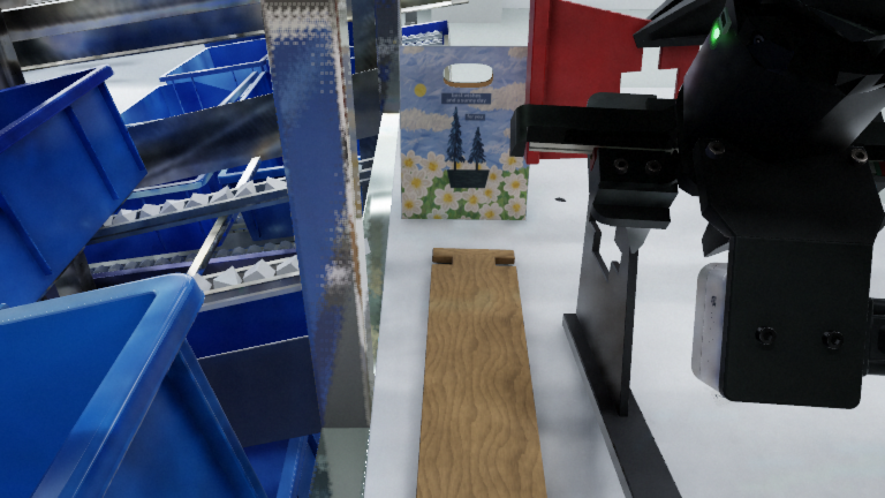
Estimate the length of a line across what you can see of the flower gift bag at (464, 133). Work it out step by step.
True size ≈ 15.7 cm
Edge pixels: (463, 46), (465, 219)
Size in pixels = sqrt((465 - 463)^2 + (219 - 46)^2) = 173 px
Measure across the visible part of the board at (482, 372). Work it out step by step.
True size ≈ 6.9 cm
Edge pixels: (424, 372), (529, 372)
Size in pixels = 529 - 424 = 105 px
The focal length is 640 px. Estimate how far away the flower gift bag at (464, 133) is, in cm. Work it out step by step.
Depth = focal length * true size / size in pixels = 640 * 15.7 / 173 = 58.1 cm
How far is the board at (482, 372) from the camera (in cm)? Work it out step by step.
Depth = focal length * true size / size in pixels = 640 * 6.9 / 105 = 42.1 cm
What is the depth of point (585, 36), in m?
0.450
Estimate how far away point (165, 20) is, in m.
1.106
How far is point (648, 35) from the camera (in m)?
0.448
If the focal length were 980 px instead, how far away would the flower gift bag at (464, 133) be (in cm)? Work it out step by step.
Depth = focal length * true size / size in pixels = 980 * 15.7 / 173 = 88.9 cm
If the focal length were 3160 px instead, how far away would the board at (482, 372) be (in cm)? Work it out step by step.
Depth = focal length * true size / size in pixels = 3160 * 6.9 / 105 = 207.7 cm
